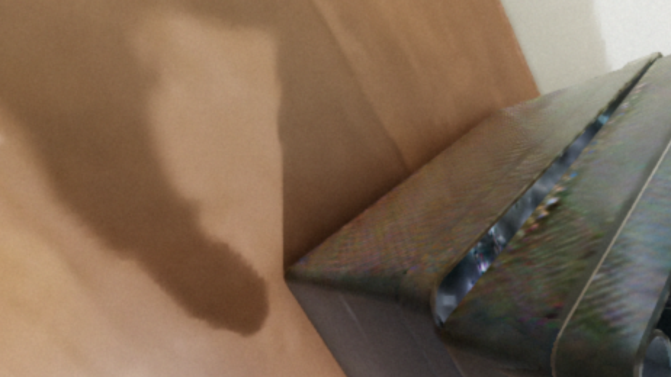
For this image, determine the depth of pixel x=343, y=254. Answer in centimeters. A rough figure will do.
16 cm
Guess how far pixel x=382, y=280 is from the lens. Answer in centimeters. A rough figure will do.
12 cm
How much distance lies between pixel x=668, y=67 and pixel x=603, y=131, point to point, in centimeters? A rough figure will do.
6 cm
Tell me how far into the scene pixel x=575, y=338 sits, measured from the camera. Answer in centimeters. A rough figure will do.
7 cm
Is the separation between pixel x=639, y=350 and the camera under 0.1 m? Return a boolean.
True
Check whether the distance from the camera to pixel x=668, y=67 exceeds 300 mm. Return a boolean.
False
